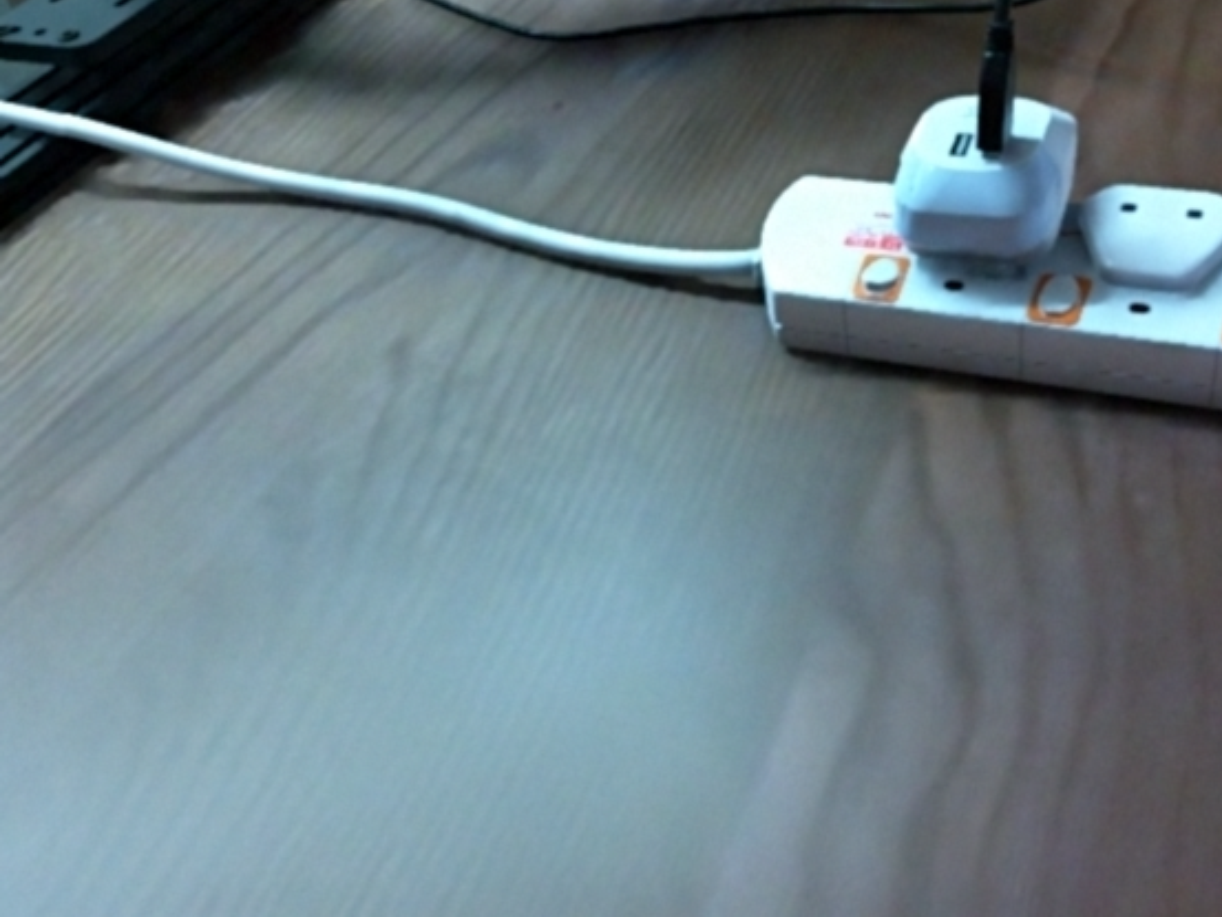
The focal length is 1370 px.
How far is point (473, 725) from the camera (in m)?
0.343
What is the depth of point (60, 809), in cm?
34.0
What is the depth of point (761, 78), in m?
0.577
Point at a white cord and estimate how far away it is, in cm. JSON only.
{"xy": [496, 224], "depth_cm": 50.3}
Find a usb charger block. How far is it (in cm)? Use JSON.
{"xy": [1019, 195], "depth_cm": 39.0}
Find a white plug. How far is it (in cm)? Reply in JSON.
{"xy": [1170, 246], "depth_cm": 39.8}
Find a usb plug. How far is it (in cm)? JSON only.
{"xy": [1002, 113], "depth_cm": 38.5}
